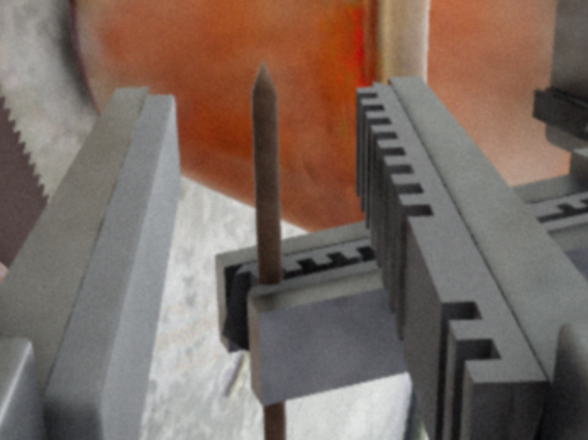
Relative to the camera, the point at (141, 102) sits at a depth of 9.1 cm.
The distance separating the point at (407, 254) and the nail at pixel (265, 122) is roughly 3.3 cm.
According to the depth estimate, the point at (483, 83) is 51.6 cm from the camera.
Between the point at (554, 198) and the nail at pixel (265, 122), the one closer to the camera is the nail at pixel (265, 122).
